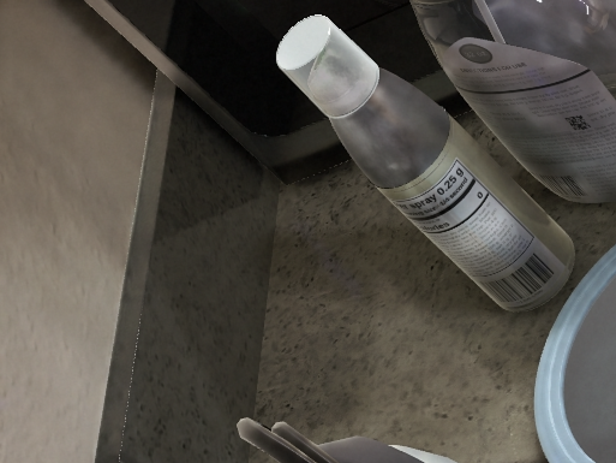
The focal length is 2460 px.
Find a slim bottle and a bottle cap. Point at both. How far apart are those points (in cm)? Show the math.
Slim bottle: pixel (510, 235), depth ~ 127.5 cm
Bottle cap: pixel (323, 60), depth ~ 118.8 cm
Difference in the image plane ~ 12.5 cm
Depth difference = 127.5 - 118.8 = 8.7 cm
Total distance = sqrt(difference in the image plane**2 + depth difference**2) = sqrt(12.5**2 + 8.7**2) = 15.2 cm
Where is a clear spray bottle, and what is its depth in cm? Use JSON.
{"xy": [531, 69], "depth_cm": 124.0}
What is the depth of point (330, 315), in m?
1.413
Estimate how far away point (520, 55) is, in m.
1.233
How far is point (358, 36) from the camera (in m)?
1.377
